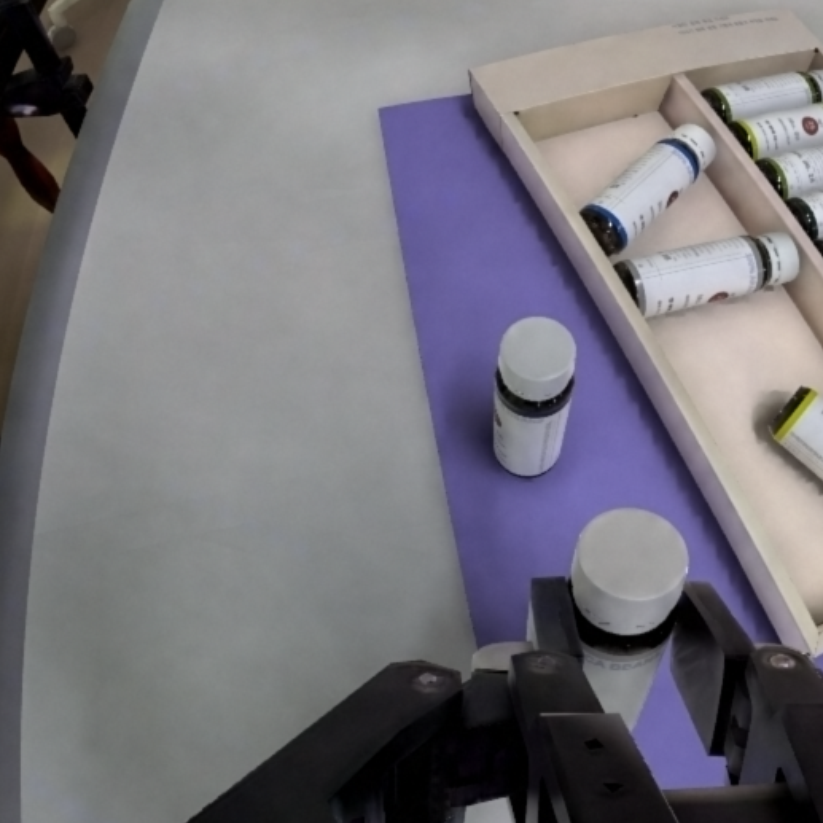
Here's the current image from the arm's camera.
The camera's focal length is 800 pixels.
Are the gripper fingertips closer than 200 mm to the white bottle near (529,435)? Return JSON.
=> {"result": true}
